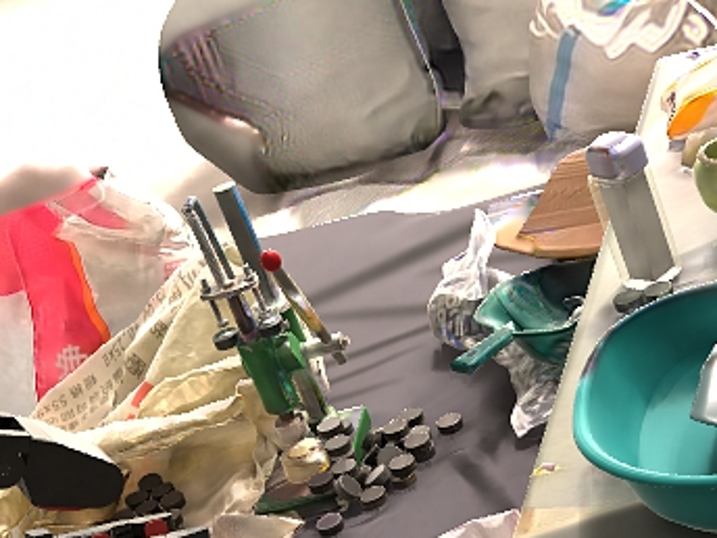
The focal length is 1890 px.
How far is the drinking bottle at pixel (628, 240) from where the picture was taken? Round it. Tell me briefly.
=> Close to 209 cm.
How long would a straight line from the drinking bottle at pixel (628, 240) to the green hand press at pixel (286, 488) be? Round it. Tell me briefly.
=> That's roughly 57 cm.
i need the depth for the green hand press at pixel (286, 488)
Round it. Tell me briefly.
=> Around 237 cm.
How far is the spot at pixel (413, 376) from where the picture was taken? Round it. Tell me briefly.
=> Approximately 259 cm.
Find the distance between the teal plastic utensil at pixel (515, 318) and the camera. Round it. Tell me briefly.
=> Maybe 248 cm.
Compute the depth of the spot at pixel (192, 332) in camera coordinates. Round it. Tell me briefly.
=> Around 262 cm.
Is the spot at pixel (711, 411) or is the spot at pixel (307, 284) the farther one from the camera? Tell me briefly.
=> That's the spot at pixel (307, 284).
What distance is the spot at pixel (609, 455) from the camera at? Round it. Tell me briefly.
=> 172 cm.
